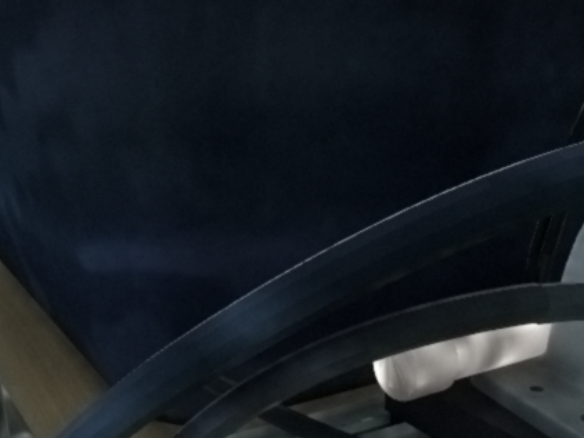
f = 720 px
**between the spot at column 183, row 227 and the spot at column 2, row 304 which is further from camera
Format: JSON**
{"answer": "spot at column 2, row 304"}

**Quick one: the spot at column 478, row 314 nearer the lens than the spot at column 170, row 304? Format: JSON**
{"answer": true}

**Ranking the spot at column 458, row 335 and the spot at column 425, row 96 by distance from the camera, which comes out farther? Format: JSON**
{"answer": "spot at column 425, row 96"}

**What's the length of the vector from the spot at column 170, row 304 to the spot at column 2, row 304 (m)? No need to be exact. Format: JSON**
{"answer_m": 0.28}

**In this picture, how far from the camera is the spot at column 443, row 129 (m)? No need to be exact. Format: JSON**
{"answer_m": 0.31}

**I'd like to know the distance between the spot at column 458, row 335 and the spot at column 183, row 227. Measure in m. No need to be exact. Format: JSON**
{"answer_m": 0.15}

